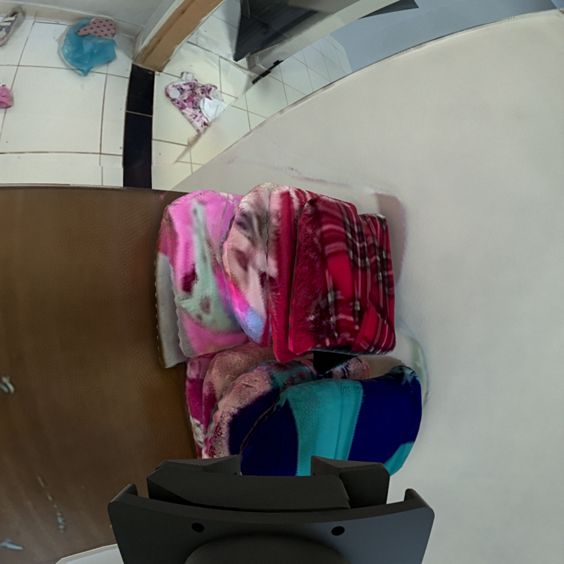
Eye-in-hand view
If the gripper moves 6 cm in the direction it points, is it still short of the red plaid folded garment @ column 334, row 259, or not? No.
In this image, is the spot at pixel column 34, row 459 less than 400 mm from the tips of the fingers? Yes.
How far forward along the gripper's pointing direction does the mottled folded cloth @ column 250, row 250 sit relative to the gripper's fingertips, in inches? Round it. 2 in.
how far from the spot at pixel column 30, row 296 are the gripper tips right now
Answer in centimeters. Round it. 24 cm.
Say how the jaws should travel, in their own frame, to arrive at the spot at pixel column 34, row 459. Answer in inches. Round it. Left 9 in, down 2 in, forward 1 in.
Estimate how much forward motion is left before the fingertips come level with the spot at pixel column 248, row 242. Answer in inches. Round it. 2 in.
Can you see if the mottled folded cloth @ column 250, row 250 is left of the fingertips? Yes.
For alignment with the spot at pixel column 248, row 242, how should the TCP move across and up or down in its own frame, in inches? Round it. Left 1 in, up 6 in.
